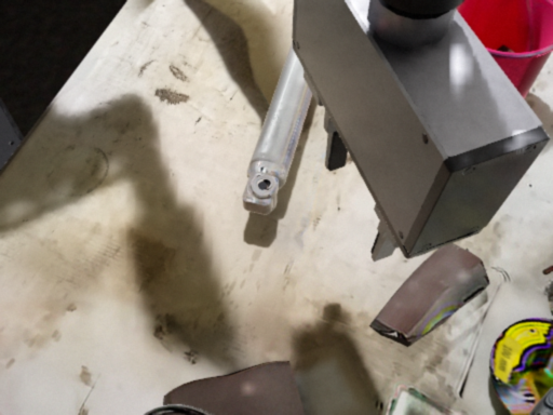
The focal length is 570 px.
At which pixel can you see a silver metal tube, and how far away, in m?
(283, 135), 0.526 m

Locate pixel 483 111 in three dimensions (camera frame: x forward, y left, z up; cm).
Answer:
(22.2, -8.1, 3.7)

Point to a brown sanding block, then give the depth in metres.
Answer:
(428, 295), 0.488 metres

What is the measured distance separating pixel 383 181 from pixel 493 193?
52 millimetres

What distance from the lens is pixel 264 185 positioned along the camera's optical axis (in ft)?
1.644

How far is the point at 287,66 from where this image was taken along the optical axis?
0.574 meters

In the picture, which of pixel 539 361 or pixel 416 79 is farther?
pixel 539 361

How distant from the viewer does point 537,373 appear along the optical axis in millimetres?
450

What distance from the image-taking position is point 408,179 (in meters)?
0.247

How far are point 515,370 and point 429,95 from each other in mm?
313

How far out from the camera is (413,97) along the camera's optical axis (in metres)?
0.225

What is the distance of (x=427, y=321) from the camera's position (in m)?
0.476

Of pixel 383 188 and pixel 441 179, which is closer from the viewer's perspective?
pixel 441 179

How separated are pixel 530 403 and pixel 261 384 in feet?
0.689

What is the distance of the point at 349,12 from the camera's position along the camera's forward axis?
0.250m

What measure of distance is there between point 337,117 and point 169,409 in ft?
0.759

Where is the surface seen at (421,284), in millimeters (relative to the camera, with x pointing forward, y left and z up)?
(497, -127, -68)

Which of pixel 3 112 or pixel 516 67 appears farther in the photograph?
pixel 3 112

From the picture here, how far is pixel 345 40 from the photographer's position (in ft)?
0.870
